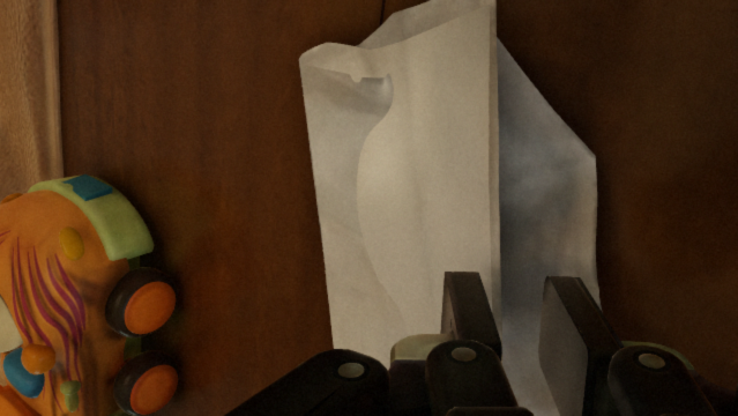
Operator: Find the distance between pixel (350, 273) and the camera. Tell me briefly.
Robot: In this image, the depth of pixel (350, 273) is roughly 239 mm.
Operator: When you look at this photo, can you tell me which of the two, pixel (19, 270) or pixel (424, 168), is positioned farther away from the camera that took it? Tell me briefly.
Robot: Of pixel (19, 270) and pixel (424, 168), the one with the larger depth is pixel (19, 270).
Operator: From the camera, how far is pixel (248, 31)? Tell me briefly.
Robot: Pixel (248, 31) has a depth from the camera of 258 mm.
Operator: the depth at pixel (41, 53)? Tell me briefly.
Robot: The range from the camera to pixel (41, 53) is 350 mm.
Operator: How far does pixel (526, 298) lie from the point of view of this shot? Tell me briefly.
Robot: The estimated depth of pixel (526, 298) from the camera is 195 mm.
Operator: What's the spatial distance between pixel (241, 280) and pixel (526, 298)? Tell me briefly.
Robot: The direct distance between pixel (241, 280) and pixel (526, 298) works out to 137 mm.
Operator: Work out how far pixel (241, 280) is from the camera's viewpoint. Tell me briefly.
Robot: Pixel (241, 280) appears at a camera distance of 297 mm.
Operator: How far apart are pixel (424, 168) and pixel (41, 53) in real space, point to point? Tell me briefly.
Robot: The real-world distance between pixel (424, 168) and pixel (41, 53) is approximately 234 mm.
